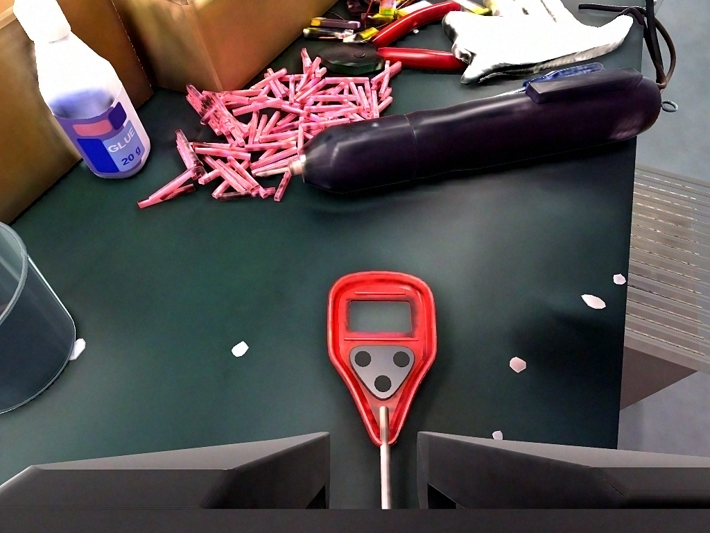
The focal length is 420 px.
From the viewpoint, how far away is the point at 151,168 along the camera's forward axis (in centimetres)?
22.6

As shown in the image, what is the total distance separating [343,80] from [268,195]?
0.100 meters

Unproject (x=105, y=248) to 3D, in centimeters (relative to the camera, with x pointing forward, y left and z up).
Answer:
(19.6, 11.7, 0.9)

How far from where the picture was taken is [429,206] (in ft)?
0.698

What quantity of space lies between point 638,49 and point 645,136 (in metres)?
1.385

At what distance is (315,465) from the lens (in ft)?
0.236

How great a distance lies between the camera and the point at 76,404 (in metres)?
0.155

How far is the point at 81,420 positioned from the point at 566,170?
0.255 meters

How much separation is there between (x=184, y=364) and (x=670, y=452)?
1.046 m

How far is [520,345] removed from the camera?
170 millimetres

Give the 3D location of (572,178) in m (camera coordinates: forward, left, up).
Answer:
(0.225, -0.118, 0.048)

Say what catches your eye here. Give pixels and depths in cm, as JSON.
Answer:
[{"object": "white glue bottle", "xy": [111, 150], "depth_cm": 20.5}, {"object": "red-handled pliers", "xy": [353, 57], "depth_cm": 27.4}, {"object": "white glove", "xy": [513, 33], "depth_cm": 29.0}, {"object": "red thermometer shell", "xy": [412, 320], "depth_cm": 17.2}, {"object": "grey triangular keypad", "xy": [382, 368], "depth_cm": 15.9}]

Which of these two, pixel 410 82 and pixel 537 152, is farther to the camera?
pixel 410 82

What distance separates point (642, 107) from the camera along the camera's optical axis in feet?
0.703

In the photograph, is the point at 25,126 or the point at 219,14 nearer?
the point at 25,126

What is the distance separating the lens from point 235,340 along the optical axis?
0.559 feet

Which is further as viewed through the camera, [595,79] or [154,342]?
[595,79]

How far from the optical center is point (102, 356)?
166 mm
